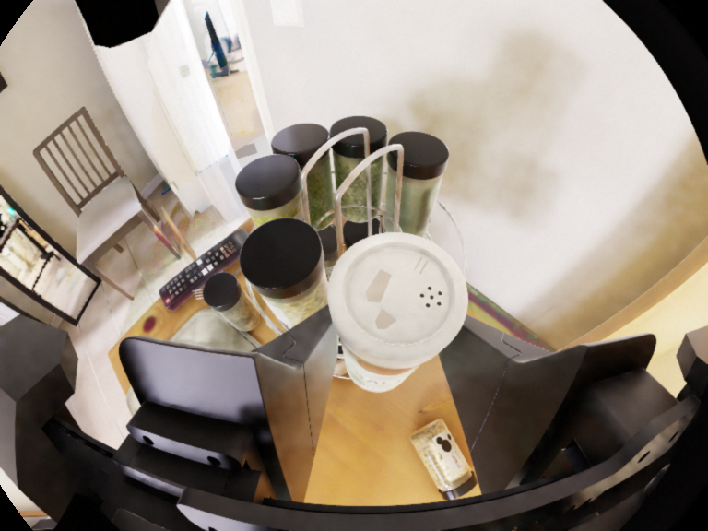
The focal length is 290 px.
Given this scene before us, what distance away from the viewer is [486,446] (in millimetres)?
62

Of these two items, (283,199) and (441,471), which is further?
(441,471)

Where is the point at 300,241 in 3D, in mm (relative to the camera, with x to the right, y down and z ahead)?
(-28, -13, 147)

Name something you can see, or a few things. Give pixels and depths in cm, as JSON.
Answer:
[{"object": "spice jar", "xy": [453, 469], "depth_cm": 23.3}, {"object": "white salt shaker", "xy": [383, 280], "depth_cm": 8.3}]

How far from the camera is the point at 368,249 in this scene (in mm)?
87

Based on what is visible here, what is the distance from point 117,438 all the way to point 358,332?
1.762m

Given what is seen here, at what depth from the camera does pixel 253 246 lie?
0.146 m

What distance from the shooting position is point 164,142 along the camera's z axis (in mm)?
1167

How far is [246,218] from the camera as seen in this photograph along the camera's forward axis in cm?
160.8

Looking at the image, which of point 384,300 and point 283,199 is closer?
point 384,300

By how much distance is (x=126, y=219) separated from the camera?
1.066 meters

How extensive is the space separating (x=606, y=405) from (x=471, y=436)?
0.158 feet

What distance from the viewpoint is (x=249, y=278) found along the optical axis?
5.37 inches

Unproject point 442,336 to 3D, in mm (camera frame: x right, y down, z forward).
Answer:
(24, 19, 72)

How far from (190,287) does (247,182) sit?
276 mm

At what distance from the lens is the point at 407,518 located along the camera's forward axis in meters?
0.024

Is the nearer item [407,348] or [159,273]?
[407,348]
